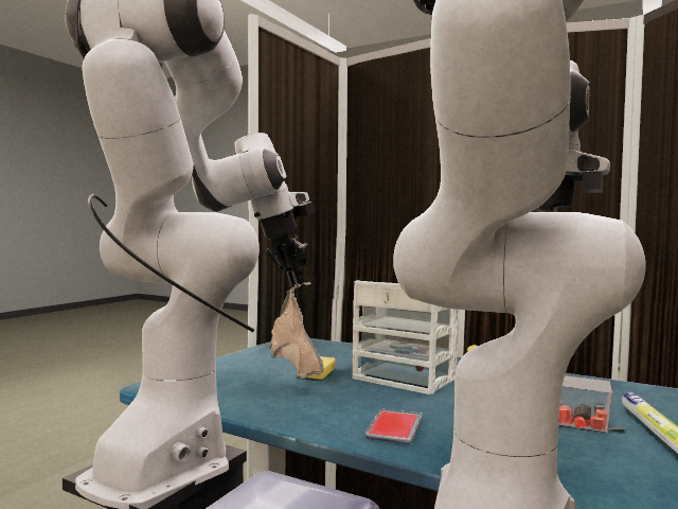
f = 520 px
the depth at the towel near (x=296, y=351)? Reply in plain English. The depth of the towel near (x=296, y=351) is 1200 millimeters.
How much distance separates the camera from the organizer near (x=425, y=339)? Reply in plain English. The z-distance from the camera to the organizer near (x=425, y=339) is 1174 millimeters.
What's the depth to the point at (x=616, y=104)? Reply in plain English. The depth of the point at (x=616, y=104) is 1604 millimeters.
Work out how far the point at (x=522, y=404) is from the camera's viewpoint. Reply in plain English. The distance between the camera and the point at (x=522, y=404) comes out to 522 millimeters.
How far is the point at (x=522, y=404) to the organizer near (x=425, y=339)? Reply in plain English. The straight-line distance between the point at (x=522, y=404) and the organizer near (x=425, y=339) is 653 millimeters.
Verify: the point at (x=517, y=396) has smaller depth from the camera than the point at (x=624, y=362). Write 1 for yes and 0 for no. 1
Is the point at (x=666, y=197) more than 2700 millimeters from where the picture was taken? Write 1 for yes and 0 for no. 0
